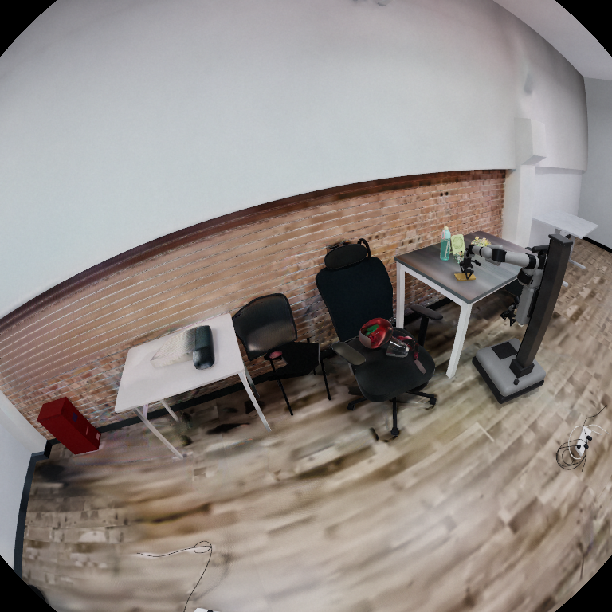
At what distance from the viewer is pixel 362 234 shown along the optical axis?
1.956 meters

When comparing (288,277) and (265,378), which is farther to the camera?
(265,378)

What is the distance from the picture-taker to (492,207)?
7.708ft

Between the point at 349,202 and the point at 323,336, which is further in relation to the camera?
the point at 323,336

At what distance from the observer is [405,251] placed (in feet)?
7.124

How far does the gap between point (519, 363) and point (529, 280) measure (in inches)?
26.00

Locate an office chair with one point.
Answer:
(347, 293)

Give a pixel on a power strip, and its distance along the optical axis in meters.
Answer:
(583, 437), 1.043 meters

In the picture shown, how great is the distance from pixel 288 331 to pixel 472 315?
1.945 metres

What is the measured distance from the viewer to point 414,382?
4.745 feet

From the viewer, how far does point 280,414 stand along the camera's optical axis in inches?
76.68

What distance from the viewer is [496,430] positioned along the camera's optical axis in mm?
1426

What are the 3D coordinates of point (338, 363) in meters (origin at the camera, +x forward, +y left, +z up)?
(2.302, -0.279, -0.499)

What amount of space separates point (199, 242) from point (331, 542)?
1.941m

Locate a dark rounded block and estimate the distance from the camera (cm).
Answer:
[200,358], 138.5 cm

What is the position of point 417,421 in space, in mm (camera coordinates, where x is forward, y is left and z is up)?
(1677, -778, -812)

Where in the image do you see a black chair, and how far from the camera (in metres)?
[264, 329], 1.878 metres

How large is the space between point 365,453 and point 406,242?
1.665m

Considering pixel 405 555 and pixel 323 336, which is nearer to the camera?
pixel 405 555

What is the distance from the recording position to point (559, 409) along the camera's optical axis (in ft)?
4.376

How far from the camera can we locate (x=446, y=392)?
181.6 centimetres
